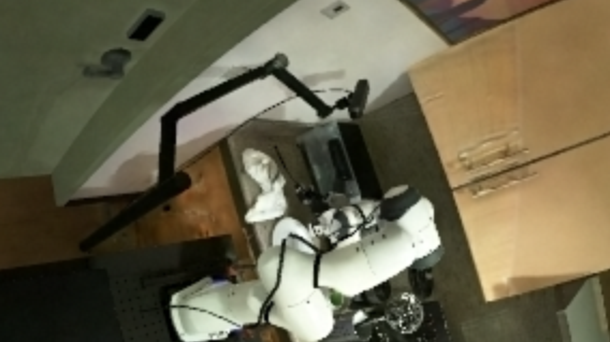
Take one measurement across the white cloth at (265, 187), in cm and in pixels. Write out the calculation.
Real size ≈ 23.2 cm
Edges: (264, 153), (266, 219)
Size in pixels = √((266 − 264)² + (219 − 153)²) = 66 px
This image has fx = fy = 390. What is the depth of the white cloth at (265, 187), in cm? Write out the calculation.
Depth = focal length × real size ÷ size in pixels = 390 × 23.2 ÷ 66 = 137.1 cm
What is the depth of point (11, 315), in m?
0.555
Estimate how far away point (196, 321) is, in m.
0.924
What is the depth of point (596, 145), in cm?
102.6
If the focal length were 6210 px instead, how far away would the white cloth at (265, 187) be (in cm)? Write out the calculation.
Depth = focal length × real size ÷ size in pixels = 6210 × 23.2 ÷ 66 = 2182.9 cm
